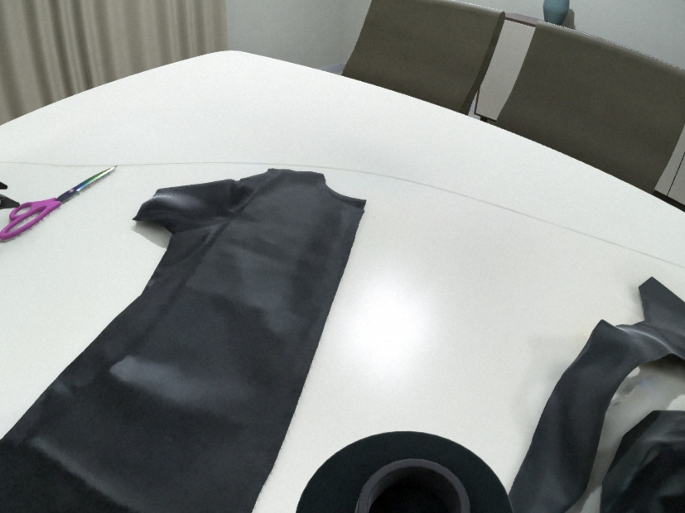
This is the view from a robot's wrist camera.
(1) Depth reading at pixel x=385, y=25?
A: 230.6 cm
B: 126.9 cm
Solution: B: 126.9 cm
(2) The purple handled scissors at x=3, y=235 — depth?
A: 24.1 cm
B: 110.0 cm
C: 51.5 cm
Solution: C: 51.5 cm
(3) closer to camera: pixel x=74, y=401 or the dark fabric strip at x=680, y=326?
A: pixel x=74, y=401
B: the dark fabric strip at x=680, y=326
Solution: A: pixel x=74, y=401
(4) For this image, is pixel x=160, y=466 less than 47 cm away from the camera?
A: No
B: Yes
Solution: B: Yes
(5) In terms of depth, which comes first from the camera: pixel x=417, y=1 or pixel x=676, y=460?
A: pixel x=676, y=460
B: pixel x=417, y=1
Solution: A: pixel x=676, y=460
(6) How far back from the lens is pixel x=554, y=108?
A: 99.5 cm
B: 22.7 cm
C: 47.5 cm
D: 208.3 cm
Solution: A: 99.5 cm
